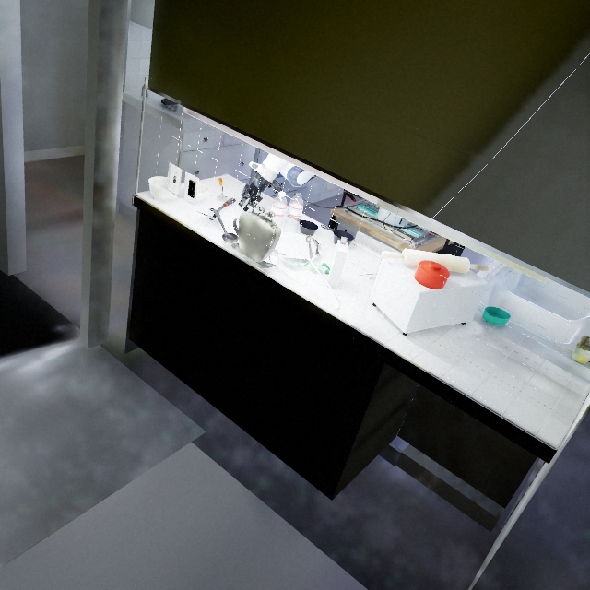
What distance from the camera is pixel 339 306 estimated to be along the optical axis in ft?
6.95

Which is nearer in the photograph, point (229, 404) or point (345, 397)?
point (345, 397)

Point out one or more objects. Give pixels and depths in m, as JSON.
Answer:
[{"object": "white box", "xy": [463, 300], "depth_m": 2.141}, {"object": "wooden rolling pin", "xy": [451, 260], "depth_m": 2.126}]

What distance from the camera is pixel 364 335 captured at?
6.705 feet

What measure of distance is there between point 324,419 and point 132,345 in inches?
50.45

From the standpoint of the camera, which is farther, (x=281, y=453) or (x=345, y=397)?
(x=281, y=453)

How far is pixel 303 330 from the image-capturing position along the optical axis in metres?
2.25

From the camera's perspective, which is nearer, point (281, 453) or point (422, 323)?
point (422, 323)

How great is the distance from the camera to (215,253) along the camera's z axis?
2388 millimetres

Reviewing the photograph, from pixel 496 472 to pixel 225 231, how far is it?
1616 millimetres

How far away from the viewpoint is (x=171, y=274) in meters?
2.66

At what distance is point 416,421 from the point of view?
277.6cm

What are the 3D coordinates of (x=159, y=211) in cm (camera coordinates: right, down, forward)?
(-59.4, -36.7, 253.0)

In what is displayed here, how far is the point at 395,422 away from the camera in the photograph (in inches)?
105.34

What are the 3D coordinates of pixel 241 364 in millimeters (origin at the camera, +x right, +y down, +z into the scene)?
(-234, 307, 2540)

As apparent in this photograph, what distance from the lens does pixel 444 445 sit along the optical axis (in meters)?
2.72

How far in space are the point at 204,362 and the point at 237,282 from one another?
1.680 feet

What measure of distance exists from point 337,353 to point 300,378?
0.25 metres
